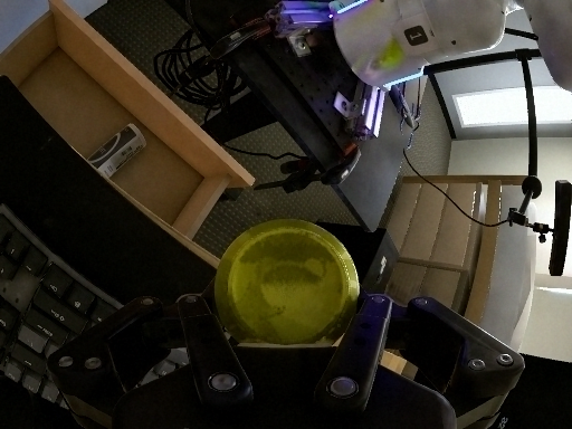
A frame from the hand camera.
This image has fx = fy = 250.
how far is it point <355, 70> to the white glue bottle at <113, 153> 365mm.
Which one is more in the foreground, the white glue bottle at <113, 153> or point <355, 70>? The white glue bottle at <113, 153>.
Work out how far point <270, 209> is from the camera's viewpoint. 1240mm.
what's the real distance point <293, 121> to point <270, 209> 900mm.
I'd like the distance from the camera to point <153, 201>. 352mm.
